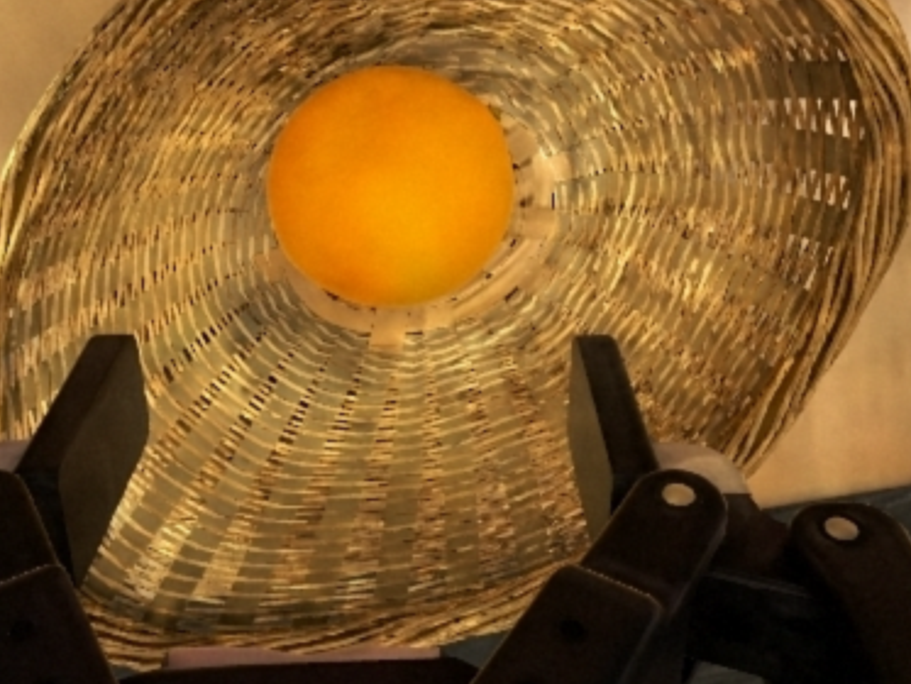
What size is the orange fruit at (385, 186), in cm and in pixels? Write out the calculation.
Real span ≈ 5.6 cm
Edges: (266, 186), (515, 186)
Span in pixels = 515 − 266 = 249 px
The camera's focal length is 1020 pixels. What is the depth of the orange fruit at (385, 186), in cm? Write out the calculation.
Depth = focal length × real span ÷ span in pixels = 1020 × 5.6 ÷ 249 = 22.9 cm
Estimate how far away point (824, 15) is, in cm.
19.1
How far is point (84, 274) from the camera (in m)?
0.251
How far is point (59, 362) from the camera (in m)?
0.254
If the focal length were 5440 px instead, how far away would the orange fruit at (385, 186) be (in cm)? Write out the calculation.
Depth = focal length × real span ÷ span in pixels = 5440 × 5.6 ÷ 249 = 122.3 cm
